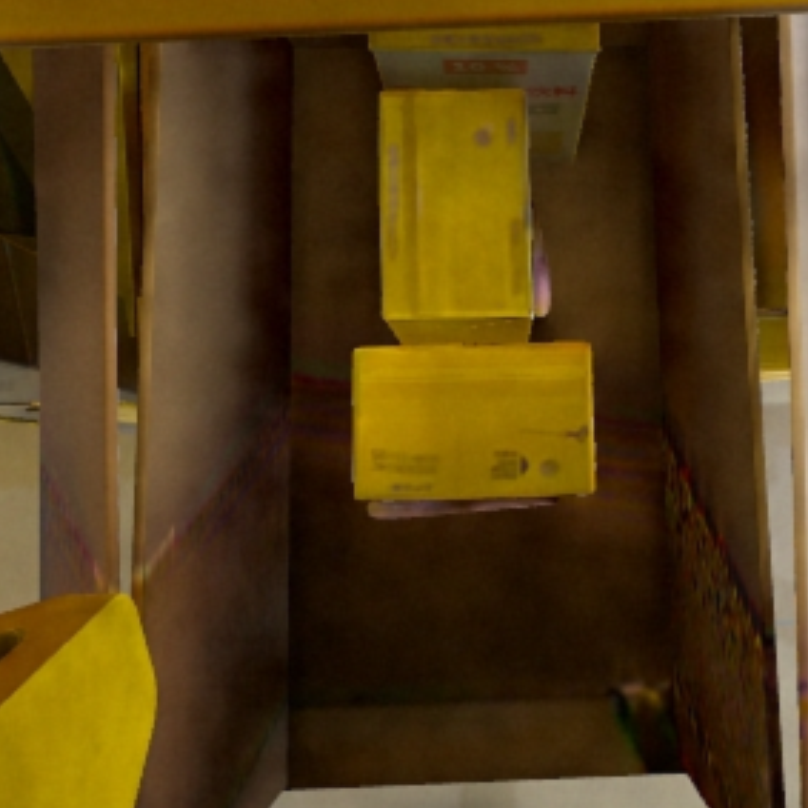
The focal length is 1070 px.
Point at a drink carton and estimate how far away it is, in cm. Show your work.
Pixel: (446, 181)
Opposite edges: (379, 218), (536, 215)
Span in the image = √((536 - 379)² + (218 - 215)²) = 157 px
Physical span ≈ 4.2 cm
Depth = focal length · physical span / span in the image = 1070 · 4.2 / 157 = 28.6 cm
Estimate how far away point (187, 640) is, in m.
0.264
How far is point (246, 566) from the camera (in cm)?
32.2
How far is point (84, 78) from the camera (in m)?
0.253
